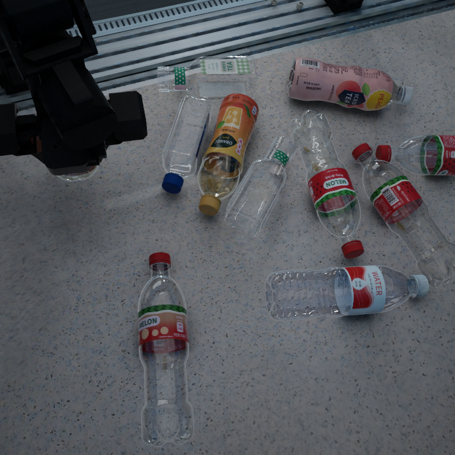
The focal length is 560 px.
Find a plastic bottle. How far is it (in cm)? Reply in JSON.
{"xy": [340, 210], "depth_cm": 79.5}
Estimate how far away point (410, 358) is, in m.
0.763
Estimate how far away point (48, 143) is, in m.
0.610
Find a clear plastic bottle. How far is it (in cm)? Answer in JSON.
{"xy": [157, 425], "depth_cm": 63.8}
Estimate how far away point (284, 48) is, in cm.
103.5
